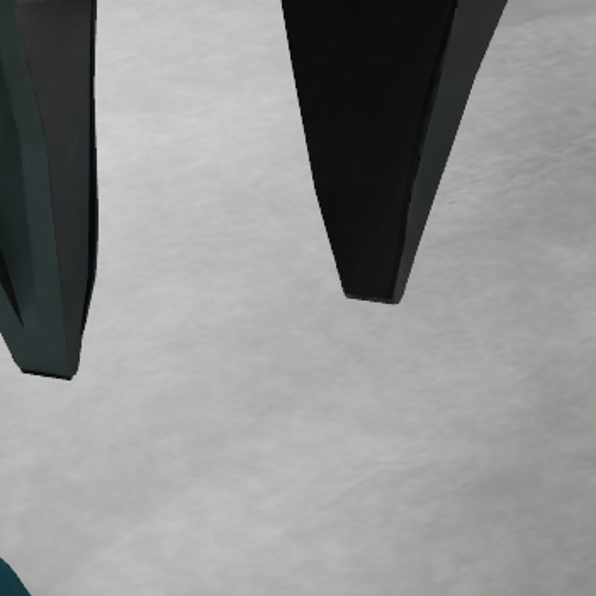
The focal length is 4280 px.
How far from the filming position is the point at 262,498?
759mm

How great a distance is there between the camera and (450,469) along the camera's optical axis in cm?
76.3

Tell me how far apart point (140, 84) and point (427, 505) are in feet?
0.615

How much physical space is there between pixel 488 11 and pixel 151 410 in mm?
160

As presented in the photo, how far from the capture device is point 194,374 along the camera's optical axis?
0.800 m

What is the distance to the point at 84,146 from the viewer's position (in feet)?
1.936

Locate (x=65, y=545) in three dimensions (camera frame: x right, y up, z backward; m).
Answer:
(-0.041, -0.043, -0.751)

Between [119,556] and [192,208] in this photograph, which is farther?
[192,208]

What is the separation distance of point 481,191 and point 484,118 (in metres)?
0.033

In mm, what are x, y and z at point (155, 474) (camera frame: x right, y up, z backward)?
(-26, -32, -769)

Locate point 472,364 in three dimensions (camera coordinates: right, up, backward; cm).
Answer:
(3.2, -1.2, -79.5)

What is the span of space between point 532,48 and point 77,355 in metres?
0.326

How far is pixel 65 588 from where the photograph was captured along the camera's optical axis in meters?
0.739

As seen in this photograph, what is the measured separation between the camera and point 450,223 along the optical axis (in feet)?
2.771

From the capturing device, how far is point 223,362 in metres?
0.803

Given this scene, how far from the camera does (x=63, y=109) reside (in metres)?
0.585

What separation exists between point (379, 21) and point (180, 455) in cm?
14.2

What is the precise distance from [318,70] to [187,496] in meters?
0.123

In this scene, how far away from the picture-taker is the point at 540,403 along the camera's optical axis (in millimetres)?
780
